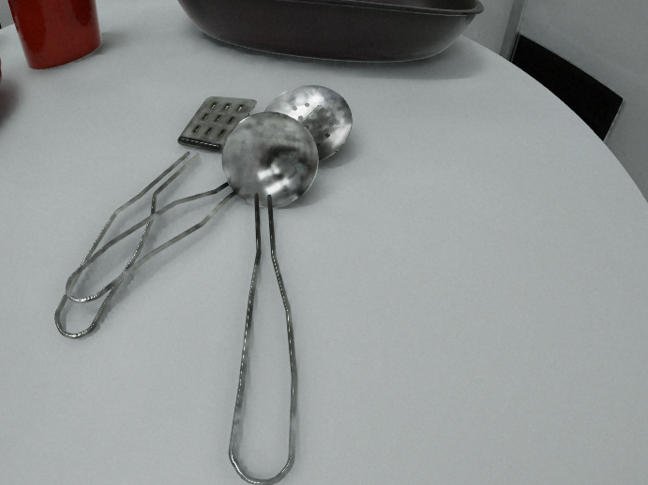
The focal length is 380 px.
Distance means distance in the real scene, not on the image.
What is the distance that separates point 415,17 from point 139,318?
9.75 inches

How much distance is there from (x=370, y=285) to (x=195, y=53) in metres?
0.244

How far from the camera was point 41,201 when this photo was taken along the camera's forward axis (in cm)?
13.9

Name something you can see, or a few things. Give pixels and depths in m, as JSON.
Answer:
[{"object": "small steel ladle", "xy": [255, 168], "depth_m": 0.153}, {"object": "metal utensil", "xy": [220, 126], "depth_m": 0.180}, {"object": "steel skimmer", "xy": [308, 93], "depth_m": 0.181}, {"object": "black frying pan", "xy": [219, 5], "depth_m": 0.223}, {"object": "red mug", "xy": [38, 5], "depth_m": 0.197}]

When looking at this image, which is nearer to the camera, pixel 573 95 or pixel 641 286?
pixel 641 286

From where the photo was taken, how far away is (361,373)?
0.110 m

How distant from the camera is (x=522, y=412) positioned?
10.5cm

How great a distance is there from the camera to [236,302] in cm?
12.0

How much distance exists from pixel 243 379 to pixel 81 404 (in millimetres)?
51

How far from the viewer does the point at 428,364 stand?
0.114m

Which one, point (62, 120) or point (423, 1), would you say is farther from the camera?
point (423, 1)

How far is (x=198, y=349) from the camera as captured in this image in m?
0.107

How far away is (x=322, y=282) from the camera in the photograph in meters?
0.131

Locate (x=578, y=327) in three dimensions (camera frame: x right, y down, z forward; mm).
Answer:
(107, 34, 130)

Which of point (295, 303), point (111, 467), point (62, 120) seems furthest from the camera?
point (62, 120)

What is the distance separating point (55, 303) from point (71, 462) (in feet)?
0.191

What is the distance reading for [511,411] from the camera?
10.5cm

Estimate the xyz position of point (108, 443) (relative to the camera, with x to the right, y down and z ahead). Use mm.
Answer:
(-58, 57, 82)
